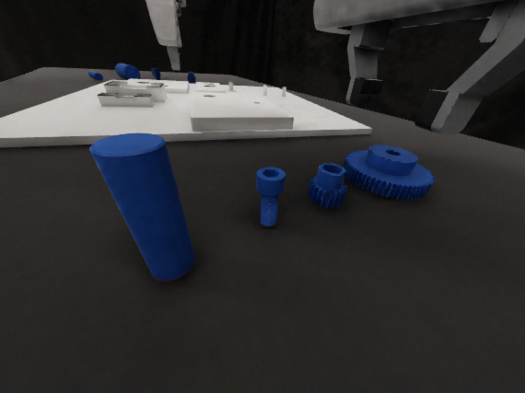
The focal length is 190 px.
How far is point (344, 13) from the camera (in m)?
0.127
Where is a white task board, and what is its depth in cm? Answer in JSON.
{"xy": [246, 104], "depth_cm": 24.7}
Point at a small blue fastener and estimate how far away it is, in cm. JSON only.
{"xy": [271, 179], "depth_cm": 8.1}
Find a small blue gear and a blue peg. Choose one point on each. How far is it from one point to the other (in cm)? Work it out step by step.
Small blue gear: at (335, 190), depth ≈ 11.3 cm
Blue peg: at (126, 168), depth ≈ 4.6 cm
Offset in the image plane ≈ 7.0 cm
Depth offset = 11.3 - 4.6 = 6.7 cm
Total distance = √(offset in the image plane² + depth offset²) = √(7.0² + 6.7²) = 9.7 cm
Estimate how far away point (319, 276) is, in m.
0.080
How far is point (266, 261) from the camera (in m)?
0.084
